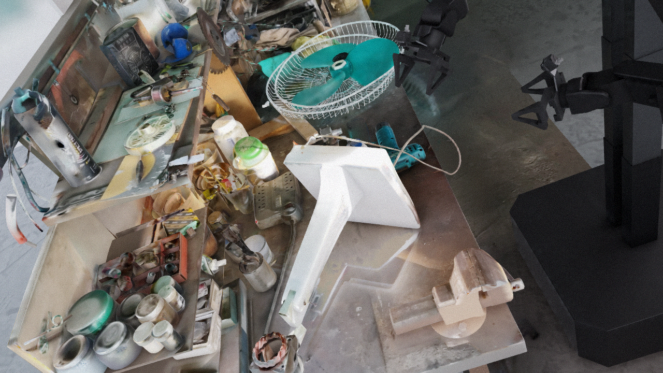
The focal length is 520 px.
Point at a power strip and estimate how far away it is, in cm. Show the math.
Location: (284, 194)
Opposite edges: (253, 202), (300, 197)
Size in the image = sqrt((300 - 253)^2 + (202 - 197)^2) = 47 px
True size ≈ 12.7 cm
Depth = focal length * true size / size in the image = 520 * 12.7 / 47 = 140.5 cm
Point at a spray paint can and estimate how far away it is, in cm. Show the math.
Location: (54, 132)
Opposite edges: (31, 108), (88, 182)
Size in the image = sqrt((88 - 31)^2 + (182 - 108)^2) = 93 px
True size ≈ 17.6 cm
Depth = focal length * true size / size in the image = 520 * 17.6 / 93 = 98.4 cm
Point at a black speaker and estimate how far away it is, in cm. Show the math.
Location: (117, 47)
Opposite edges: (113, 67), (144, 44)
Size in the image = sqrt((144 - 113)^2 + (67 - 44)^2) = 39 px
True size ≈ 10.2 cm
Depth = focal length * true size / size in the image = 520 * 10.2 / 39 = 136.0 cm
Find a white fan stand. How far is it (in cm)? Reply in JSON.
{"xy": [385, 197], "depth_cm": 105.4}
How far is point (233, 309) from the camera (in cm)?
109.7
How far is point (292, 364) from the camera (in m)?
0.90
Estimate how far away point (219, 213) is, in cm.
133.3
